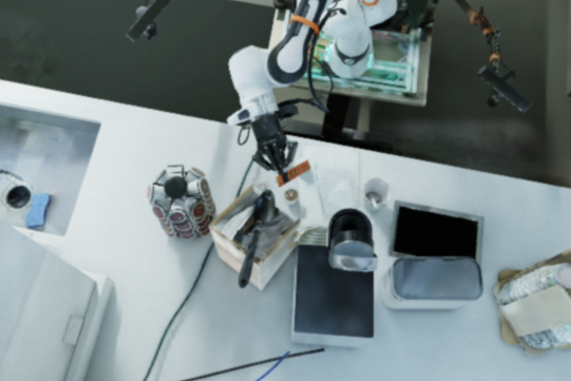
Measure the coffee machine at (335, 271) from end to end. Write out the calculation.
Actual size ≈ 38.5 cm
Endpoints: (331, 346), (339, 211)
Size in the image = √((339 - 331)² + (346 - 211)²) = 135 px
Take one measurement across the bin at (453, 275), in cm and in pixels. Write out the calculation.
Actual size ≈ 30.3 cm
Endpoints: (381, 282), (483, 282)
Size in the image = 483 - 381 = 102 px
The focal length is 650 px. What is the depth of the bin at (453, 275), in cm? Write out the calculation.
Distance from the camera = focal length × actual size / size in the image = 650 × 30.3 / 102 = 193.1 cm
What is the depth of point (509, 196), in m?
2.091
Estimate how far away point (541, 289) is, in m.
1.653
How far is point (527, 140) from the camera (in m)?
3.093
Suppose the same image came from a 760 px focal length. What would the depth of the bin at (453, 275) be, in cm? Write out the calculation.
Distance from the camera = focal length × actual size / size in the image = 760 × 30.3 / 102 = 225.8 cm
